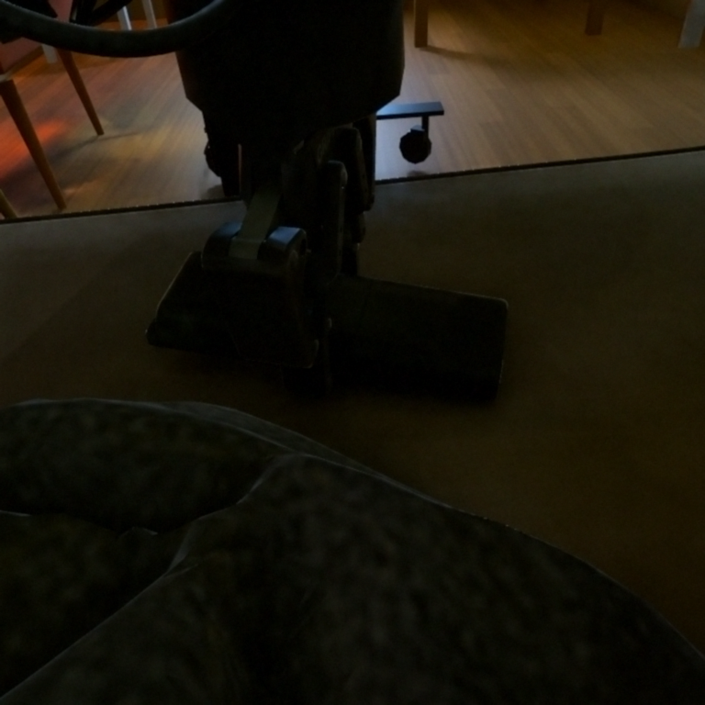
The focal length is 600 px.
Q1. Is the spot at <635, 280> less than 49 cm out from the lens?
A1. yes

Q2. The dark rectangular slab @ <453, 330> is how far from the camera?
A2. 26.2 cm

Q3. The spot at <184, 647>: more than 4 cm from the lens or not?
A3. yes

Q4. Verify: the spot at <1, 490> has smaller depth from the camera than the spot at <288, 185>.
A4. yes

